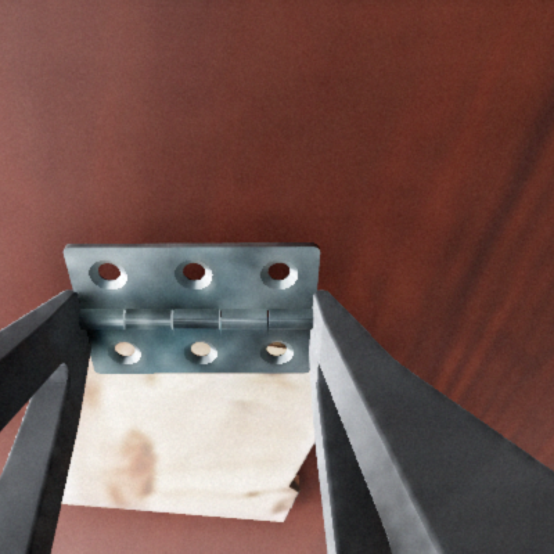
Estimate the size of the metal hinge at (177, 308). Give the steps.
Real span ~ 4.5 cm
Edges: (80, 308), (313, 308)
Apparent span = 313 - 80 = 233 px
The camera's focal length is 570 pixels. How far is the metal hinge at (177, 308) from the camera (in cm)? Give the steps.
Depth = focal length * real span / apparent span = 570 * 4.5 / 233 = 11.0 cm
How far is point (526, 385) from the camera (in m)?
0.16
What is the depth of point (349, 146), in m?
0.11
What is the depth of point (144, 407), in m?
0.15
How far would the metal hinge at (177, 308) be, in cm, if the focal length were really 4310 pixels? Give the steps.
Depth = focal length * real span / apparent span = 4310 * 4.5 / 233 = 83.2 cm
